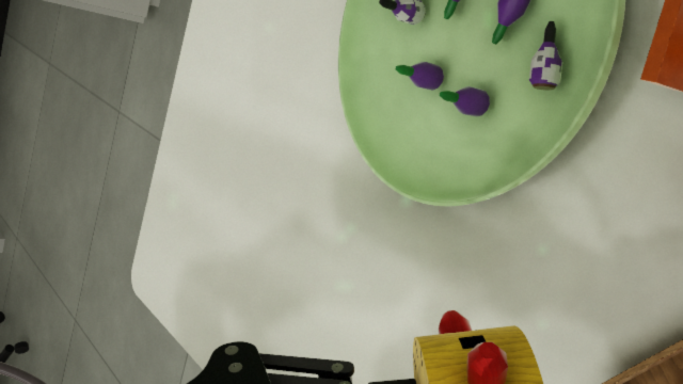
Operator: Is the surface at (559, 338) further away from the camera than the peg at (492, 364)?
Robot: Yes.
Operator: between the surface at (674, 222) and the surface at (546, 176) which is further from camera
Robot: The surface at (546, 176).
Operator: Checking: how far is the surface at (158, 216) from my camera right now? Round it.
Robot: 72 centimeters.
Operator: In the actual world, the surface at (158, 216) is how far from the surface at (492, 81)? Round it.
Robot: 41 centimeters.
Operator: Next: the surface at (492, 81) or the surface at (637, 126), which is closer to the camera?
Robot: The surface at (637, 126).
